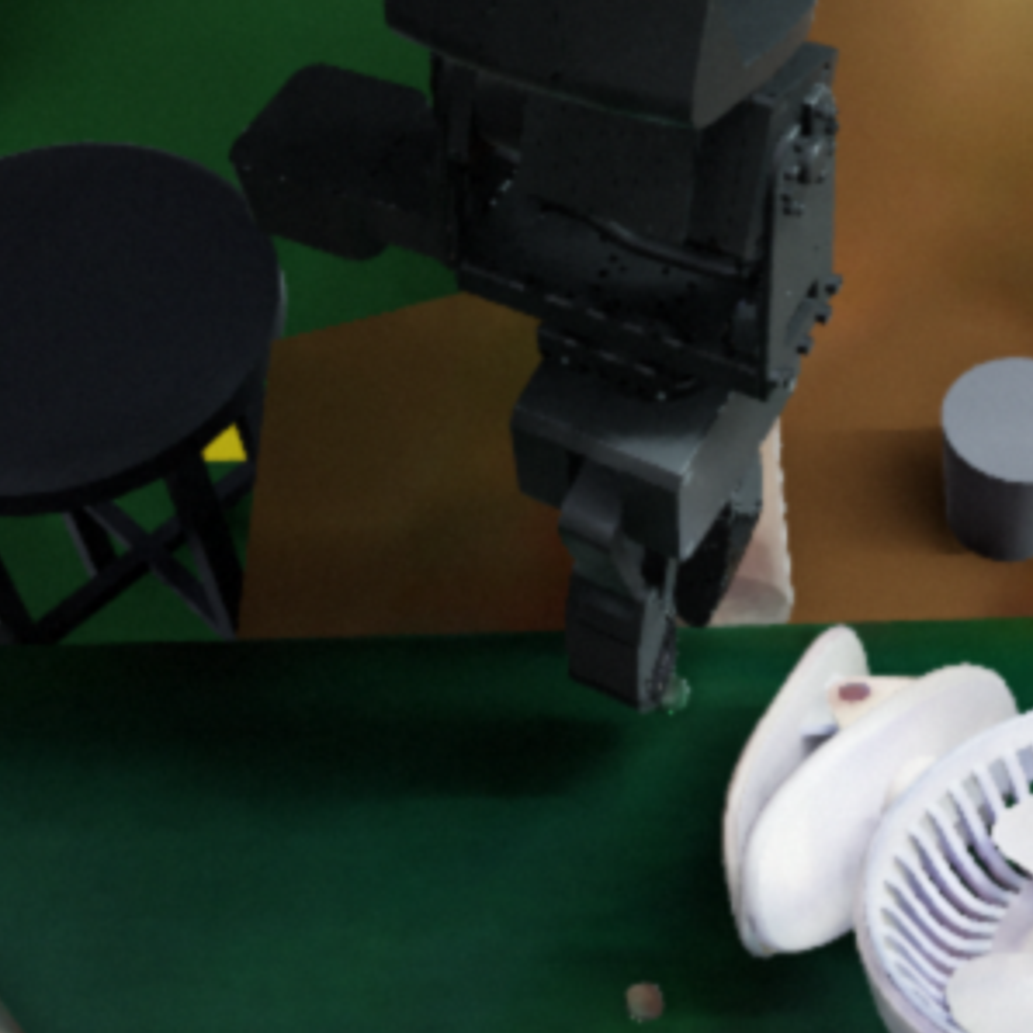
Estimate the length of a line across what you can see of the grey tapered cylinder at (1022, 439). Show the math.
Physical size ≈ 9.5 cm
Endpoints: (1022, 357), (1022, 561)
Size in the image = 561 − 357 = 204 px
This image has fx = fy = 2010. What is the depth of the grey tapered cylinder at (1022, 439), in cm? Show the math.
Depth = focal length × physical size / size in the image = 2010 × 9.5 / 204 = 93.6 cm
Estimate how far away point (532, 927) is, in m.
0.68
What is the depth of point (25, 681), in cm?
75.5
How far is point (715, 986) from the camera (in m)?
0.66
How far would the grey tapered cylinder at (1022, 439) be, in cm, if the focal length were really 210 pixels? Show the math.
Depth = focal length × physical size / size in the image = 210 × 9.5 / 204 = 9.8 cm
